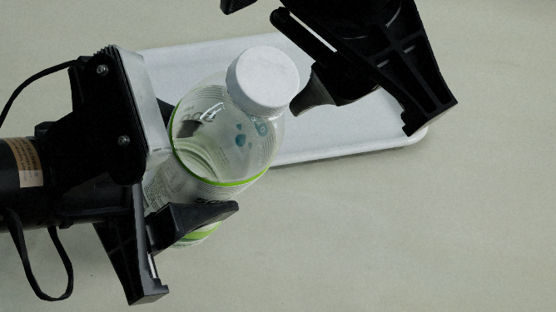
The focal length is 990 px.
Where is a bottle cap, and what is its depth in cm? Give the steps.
Position in the image: (254, 81)
Edges: (238, 106), (288, 56)
Apparent size = sqrt((288 - 238)^2 + (106 - 56)^2) = 71 px
True size: about 4.1 cm
Depth = focal length * true size / apparent size = 990 * 4.1 / 71 = 57.2 cm
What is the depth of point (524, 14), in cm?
105.6
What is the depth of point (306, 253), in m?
0.77
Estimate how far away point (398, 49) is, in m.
0.44
